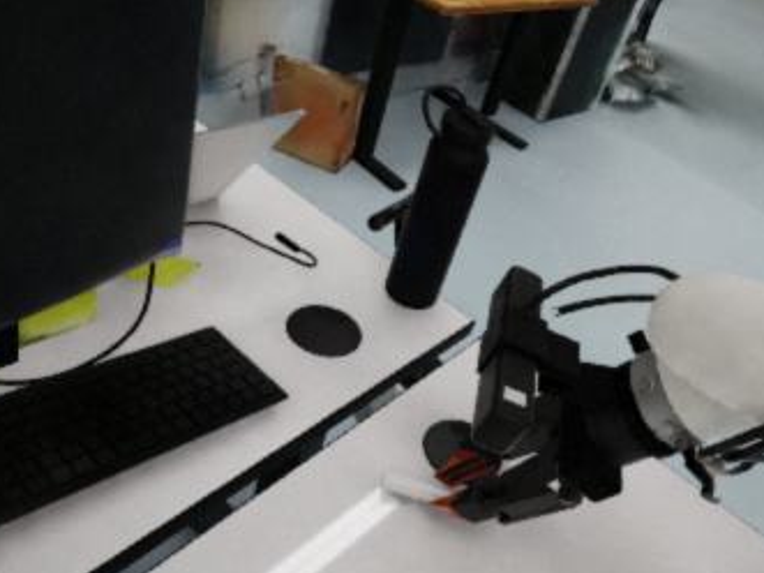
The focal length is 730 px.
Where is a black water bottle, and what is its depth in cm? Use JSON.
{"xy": [442, 204], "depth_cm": 84.7}
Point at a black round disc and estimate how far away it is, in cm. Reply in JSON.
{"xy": [338, 333], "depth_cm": 86.4}
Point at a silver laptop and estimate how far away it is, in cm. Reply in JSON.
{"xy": [236, 142], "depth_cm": 81.2}
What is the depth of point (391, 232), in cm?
256.2
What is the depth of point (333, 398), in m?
0.789
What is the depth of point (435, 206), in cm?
85.0
